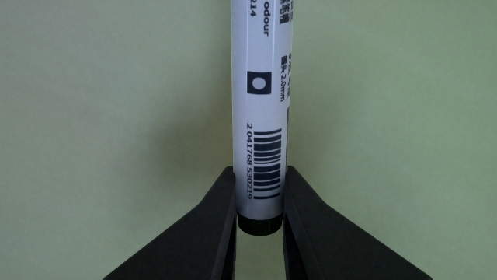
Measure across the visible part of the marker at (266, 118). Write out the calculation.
Real span: about 1.5 cm
Edge pixels: (232, 118), (289, 118)
Span in pixels = 289 - 232 = 57 px
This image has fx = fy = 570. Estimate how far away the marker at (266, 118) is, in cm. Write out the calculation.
Distance = focal length * real span / span in pixels = 570 * 1.5 / 57 = 15.0 cm
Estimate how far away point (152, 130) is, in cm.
32.0
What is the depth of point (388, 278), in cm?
9.9
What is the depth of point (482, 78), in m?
0.317
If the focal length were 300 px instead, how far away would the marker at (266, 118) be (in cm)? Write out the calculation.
Distance = focal length * real span / span in pixels = 300 * 1.5 / 57 = 7.9 cm
